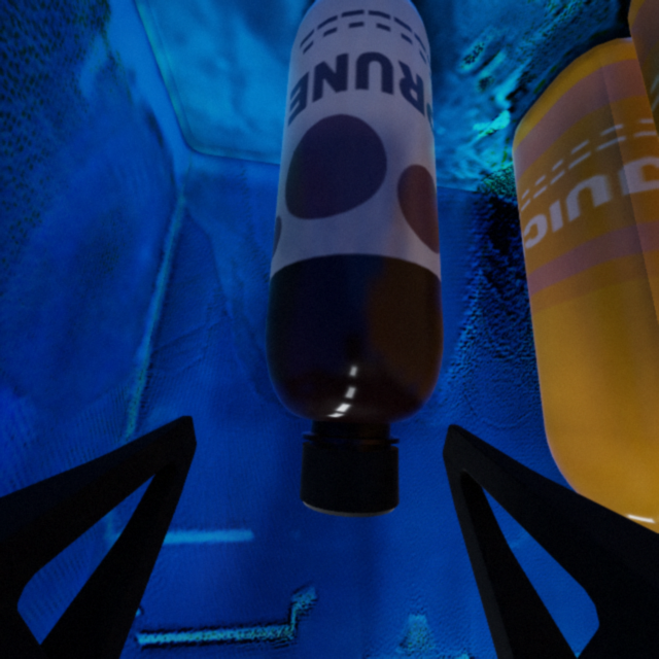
(1) How far away does the prune juice bottle located at column 343, row 239 sit from the point where this was shot?
Solution: approximately 94mm
(2) Which of these is closer to the viewer: the spot at column 124, row 653 or the spot at column 377, row 227?
Solution: the spot at column 377, row 227
(3) What distance separates the spot at column 626, row 1 from the camera?
Solution: approximately 129mm
(4) Give the depth of the spot at column 110, row 611 relative to the camera.
Solution: approximately 75mm
(5) What's the camera's distance to the spot at column 372, row 604?
Solution: approximately 182mm
